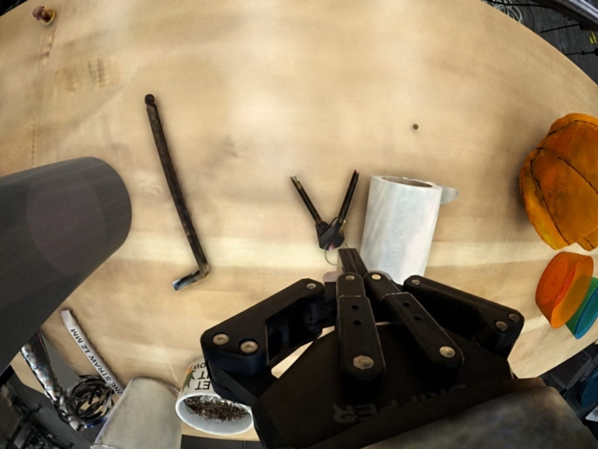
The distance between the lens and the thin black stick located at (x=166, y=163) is 18.8 cm.
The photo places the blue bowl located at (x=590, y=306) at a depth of 29.9 cm.
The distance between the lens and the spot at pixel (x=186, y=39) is 16.7 cm.
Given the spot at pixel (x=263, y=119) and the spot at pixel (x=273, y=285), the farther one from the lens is the spot at pixel (x=273, y=285).
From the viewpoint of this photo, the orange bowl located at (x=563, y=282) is 23.1 cm away.
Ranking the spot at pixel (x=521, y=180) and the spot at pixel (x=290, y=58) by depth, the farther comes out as the spot at pixel (x=521, y=180).
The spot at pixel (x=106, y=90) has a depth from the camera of 17.0 cm.
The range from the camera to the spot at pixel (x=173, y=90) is 17.9 cm.
